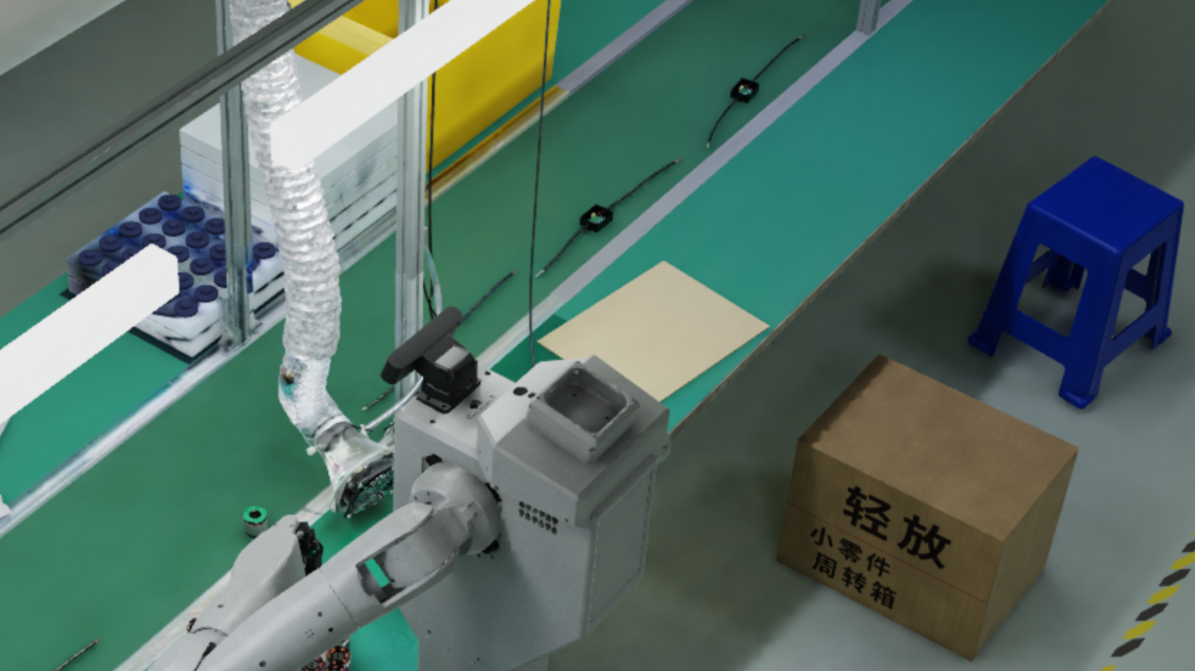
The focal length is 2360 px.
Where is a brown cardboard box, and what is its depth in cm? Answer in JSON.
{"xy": [904, 475], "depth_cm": 522.5}
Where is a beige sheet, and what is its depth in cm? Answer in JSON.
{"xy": [674, 327], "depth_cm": 495.9}
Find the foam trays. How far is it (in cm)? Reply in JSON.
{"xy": [172, 329], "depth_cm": 477.8}
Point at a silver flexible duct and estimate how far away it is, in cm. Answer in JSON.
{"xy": [312, 339], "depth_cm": 432.4}
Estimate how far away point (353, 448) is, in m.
4.41
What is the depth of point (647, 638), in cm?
534.0
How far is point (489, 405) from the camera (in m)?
3.74
